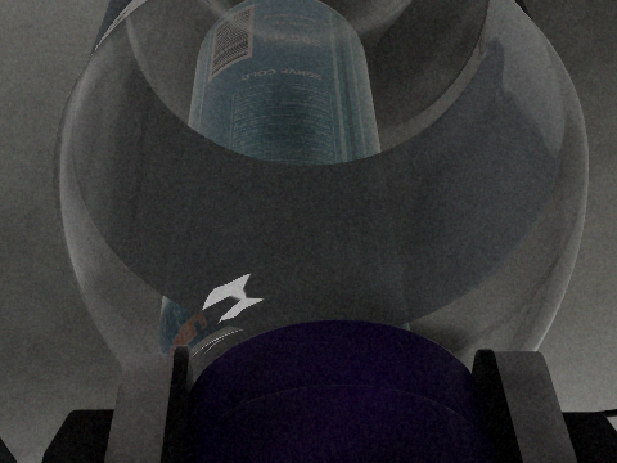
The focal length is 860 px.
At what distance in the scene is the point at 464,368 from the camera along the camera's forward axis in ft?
0.280

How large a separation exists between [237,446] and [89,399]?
1.367 ft

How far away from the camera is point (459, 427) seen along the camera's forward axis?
77mm

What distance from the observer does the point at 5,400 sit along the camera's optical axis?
466mm

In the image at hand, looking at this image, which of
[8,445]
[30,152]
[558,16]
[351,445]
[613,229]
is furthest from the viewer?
[8,445]

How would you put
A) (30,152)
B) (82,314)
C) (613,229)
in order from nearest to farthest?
(30,152)
(613,229)
(82,314)

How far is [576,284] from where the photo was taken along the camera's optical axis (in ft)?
1.380

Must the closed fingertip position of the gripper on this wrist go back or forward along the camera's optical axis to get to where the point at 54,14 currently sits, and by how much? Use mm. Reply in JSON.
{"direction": "forward", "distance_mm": 227}

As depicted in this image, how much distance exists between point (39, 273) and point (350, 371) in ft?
1.166

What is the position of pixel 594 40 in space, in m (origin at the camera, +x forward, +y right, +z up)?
(0.337, 0.110, 0.074)

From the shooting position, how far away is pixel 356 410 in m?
0.073

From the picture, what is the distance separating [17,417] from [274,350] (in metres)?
0.437

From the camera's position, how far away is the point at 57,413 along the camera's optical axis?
0.474 metres

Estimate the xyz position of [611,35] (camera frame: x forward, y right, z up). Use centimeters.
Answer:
(33.5, 11.6, 7.5)

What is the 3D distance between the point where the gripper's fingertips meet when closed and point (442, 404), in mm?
21

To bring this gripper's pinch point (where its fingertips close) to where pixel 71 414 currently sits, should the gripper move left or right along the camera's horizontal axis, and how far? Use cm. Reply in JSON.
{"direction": "left", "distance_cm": 2.6}

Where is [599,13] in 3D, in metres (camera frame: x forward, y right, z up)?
(0.329, 0.110, 0.082)

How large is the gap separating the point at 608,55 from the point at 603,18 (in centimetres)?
1.7

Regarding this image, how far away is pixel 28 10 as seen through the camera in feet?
1.052

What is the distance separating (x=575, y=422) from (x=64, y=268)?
350 mm

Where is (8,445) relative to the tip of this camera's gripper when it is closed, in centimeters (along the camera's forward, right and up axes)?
(39.7, -17.6, -10.4)

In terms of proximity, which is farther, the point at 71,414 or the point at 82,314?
the point at 82,314

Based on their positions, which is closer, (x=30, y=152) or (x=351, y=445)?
(x=351, y=445)

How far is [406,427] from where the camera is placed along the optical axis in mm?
73

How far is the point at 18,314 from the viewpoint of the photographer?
1.390ft

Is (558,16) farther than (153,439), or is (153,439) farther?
(558,16)

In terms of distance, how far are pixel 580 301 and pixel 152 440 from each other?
38.1 cm
